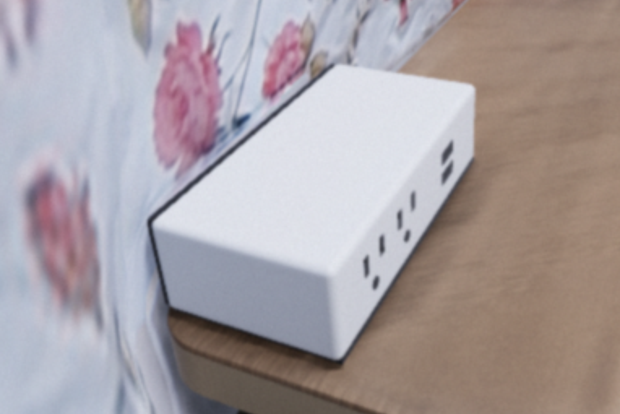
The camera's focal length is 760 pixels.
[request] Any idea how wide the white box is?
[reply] It's about 8 cm across.
